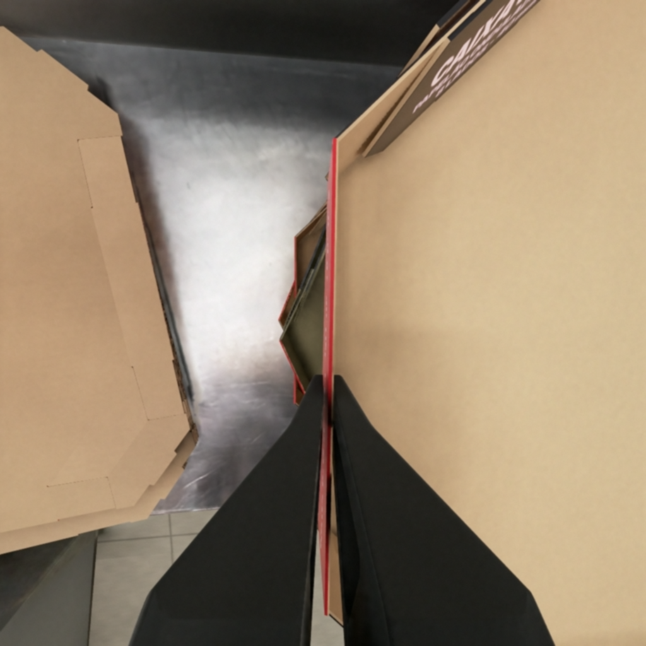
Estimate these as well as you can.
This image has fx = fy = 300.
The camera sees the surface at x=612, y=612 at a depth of 0.167 m.
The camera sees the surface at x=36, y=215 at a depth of 0.260 m.
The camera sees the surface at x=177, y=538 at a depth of 1.306 m.
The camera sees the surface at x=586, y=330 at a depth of 0.138 m.
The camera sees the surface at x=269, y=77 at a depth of 0.306 m.
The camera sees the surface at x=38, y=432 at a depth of 0.285 m.
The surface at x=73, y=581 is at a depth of 1.131 m.
